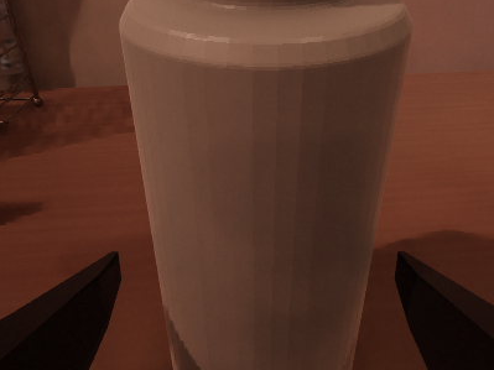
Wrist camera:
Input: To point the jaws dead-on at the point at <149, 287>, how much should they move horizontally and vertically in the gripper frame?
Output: 2.1 in to the left / 2.0 in down
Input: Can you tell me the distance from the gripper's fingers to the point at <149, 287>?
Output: about 3.6 in
